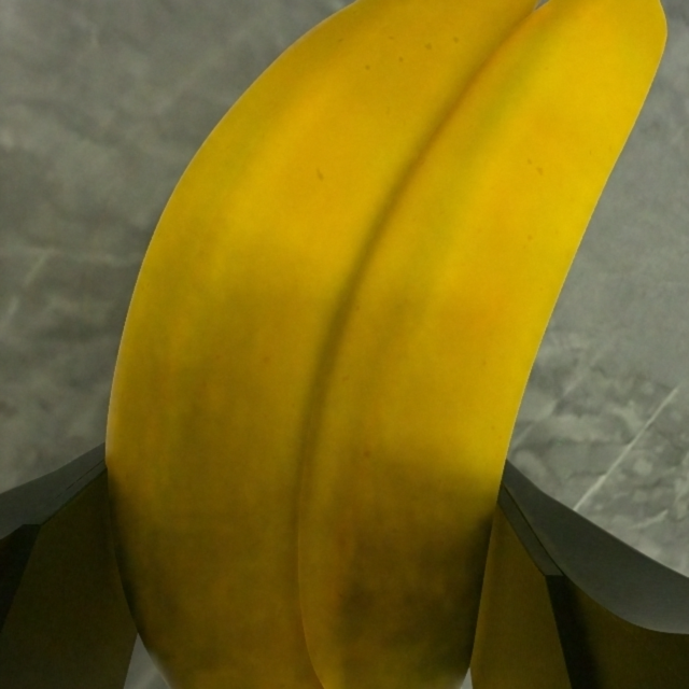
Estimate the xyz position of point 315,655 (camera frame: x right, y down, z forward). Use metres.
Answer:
(-0.005, 0.050, 0.122)

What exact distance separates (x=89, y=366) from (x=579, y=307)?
0.513 ft

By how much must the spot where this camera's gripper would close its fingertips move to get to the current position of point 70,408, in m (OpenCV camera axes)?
(-0.060, 0.000, 0.039)

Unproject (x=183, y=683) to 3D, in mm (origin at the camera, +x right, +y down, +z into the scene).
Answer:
(-25, 53, 120)

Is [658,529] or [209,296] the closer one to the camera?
[209,296]

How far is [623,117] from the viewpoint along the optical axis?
11.7 cm

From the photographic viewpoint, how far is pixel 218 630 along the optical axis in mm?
114

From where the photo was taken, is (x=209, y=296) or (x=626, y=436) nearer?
(x=209, y=296)

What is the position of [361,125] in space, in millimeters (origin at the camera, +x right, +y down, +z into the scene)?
(2, -31, 109)

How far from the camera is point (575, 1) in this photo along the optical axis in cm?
12.1

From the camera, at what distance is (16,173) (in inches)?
6.66

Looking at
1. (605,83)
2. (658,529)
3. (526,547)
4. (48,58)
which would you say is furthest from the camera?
(658,529)

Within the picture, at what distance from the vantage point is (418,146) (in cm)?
11.5

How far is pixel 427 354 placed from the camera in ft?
0.33

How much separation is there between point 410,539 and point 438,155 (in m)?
0.06

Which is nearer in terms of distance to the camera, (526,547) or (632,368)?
(526,547)

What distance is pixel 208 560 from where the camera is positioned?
0.354 ft

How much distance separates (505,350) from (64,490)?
0.06 meters

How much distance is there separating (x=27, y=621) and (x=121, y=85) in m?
0.13

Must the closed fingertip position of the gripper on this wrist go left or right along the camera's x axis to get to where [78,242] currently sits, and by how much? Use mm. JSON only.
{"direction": "left", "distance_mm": 56}

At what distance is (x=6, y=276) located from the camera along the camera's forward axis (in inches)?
6.80

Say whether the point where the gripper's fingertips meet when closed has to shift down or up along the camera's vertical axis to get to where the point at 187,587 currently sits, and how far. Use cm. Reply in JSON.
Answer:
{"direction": "down", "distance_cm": 1.9}

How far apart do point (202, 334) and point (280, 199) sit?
2.1 centimetres

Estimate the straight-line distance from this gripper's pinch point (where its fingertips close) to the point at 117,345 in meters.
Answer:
0.07

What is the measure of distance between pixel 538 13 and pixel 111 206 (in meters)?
0.10

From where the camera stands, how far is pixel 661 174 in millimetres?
256

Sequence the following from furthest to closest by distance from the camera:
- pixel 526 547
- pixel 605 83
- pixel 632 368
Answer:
pixel 632 368
pixel 605 83
pixel 526 547
